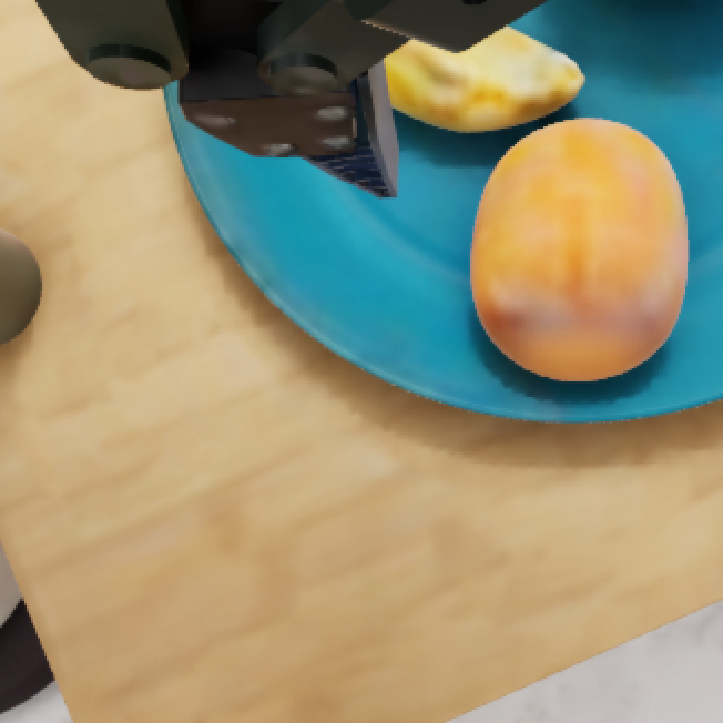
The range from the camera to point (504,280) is 231 mm.
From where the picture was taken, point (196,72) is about 112 mm away.
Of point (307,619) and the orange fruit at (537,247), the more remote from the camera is point (307,619).
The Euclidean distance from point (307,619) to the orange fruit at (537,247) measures 136 mm.
